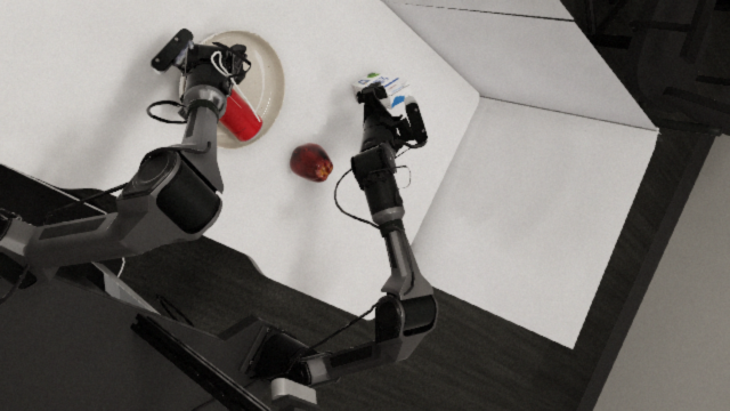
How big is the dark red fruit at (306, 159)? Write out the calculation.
Physical span ≈ 8.7 cm
Opposite edges: (292, 152), (331, 172)
Span in pixels = √((331 − 292)² + (172 − 152)²) = 44 px
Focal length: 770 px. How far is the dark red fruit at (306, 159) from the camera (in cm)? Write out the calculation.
Depth = focal length × physical span ÷ span in pixels = 770 × 8.7 ÷ 44 = 152.2 cm
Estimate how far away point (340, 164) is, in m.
1.577
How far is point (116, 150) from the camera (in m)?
1.246
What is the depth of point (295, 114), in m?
1.469
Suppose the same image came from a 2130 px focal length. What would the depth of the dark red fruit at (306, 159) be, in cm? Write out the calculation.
Depth = focal length × physical span ÷ span in pixels = 2130 × 8.7 ÷ 44 = 421.2 cm
